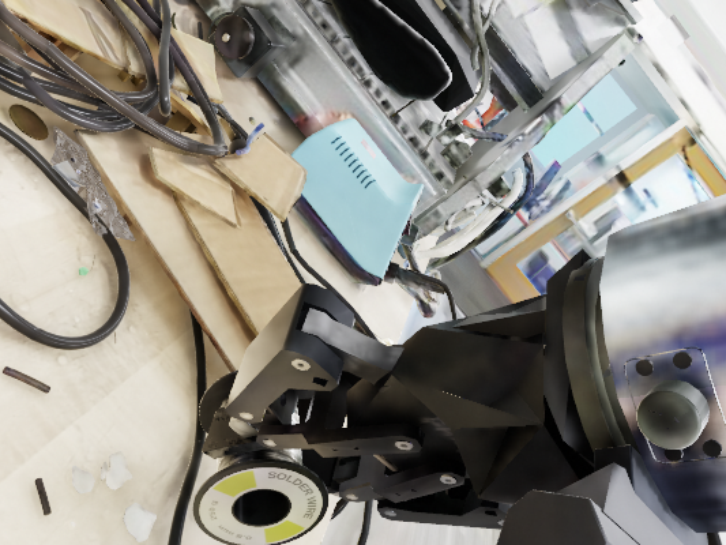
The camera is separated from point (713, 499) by 17 cm.
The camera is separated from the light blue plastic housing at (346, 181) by 64 cm.
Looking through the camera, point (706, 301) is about 16 cm away.
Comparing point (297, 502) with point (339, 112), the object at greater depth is point (339, 112).
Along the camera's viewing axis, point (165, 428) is 34 cm out.
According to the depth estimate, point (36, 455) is 27 cm from the camera.
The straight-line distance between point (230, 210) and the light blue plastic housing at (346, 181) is 22 cm.
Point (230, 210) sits 44 cm from the camera.
